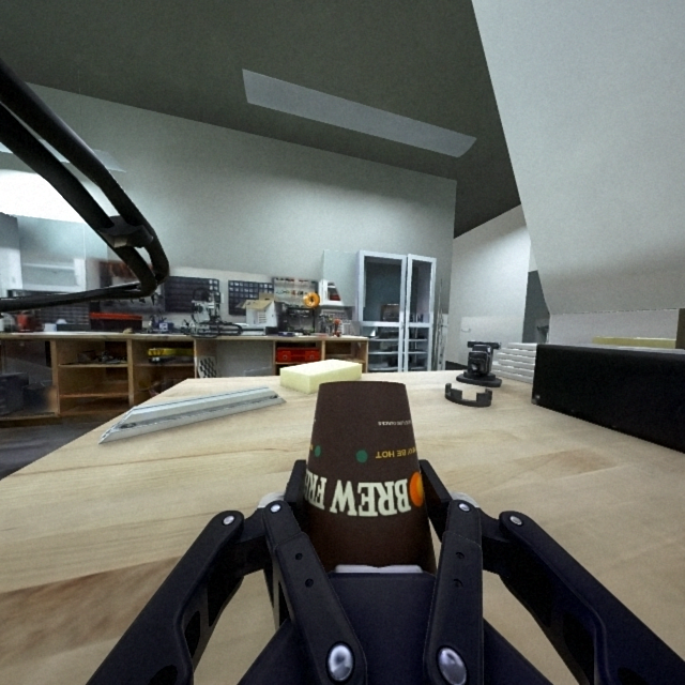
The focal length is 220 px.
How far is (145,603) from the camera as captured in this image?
0.14 metres

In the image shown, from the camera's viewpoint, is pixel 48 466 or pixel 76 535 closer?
pixel 76 535

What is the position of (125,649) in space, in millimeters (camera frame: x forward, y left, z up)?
(54, 54, -76)

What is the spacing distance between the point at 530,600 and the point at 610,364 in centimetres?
55.1

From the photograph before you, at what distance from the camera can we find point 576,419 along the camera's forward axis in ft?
1.51

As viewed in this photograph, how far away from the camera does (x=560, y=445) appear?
1.151ft

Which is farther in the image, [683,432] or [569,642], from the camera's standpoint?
[683,432]

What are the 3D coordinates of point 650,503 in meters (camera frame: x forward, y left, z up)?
(0.236, -0.333, -0.174)

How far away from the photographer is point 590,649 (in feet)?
0.22

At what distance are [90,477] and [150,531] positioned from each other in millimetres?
140

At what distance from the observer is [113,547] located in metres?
0.18

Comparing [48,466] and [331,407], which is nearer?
[331,407]

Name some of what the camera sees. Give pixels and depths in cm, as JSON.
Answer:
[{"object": "black box", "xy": [620, 395], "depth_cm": 40.1}, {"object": "silver aluminium profile", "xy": [230, 402], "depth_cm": 43.3}, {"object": "pale yellow block", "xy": [304, 374], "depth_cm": 58.2}, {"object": "black jointed clamp", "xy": [481, 371], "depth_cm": 69.4}]

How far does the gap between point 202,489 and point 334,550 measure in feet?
0.71

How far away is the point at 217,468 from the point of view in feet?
0.90

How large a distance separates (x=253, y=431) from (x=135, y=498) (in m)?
0.16

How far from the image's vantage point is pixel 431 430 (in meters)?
0.39

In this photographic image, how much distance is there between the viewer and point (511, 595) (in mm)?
151
